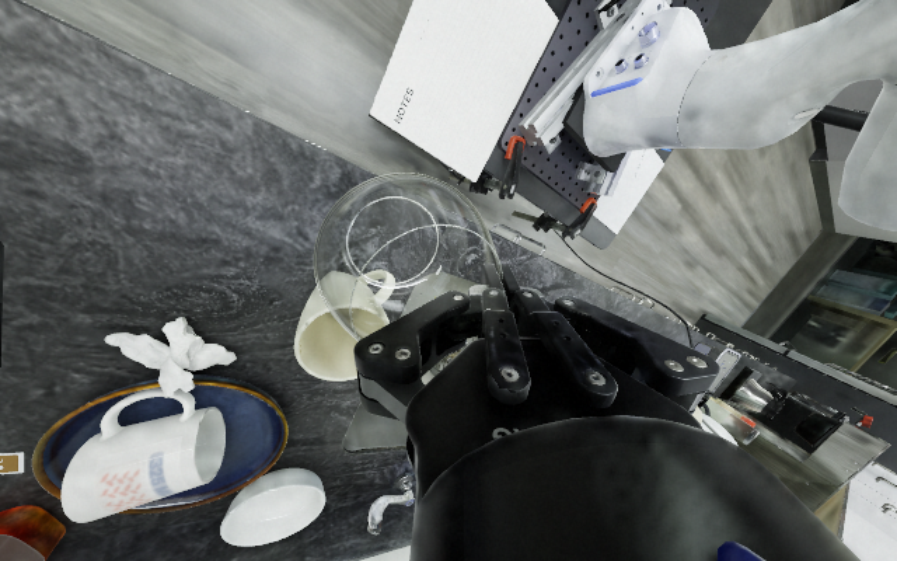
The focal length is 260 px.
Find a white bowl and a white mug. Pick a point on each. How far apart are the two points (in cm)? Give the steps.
White bowl: pixel (269, 504), depth: about 44.9 cm
White mug: pixel (145, 473), depth: about 26.1 cm
Gap across the image: about 19.1 cm
Depth gap = 44.9 - 26.1 = 18.8 cm
Distance = sqrt(gap across the image^2 + depth gap^2) = sqrt(19.1^2 + 18.8^2) = 26.8 cm
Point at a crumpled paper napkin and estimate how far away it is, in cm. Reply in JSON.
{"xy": [171, 369], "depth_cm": 28.2}
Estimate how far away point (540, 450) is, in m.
0.041
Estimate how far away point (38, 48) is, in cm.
18.8
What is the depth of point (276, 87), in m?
0.873
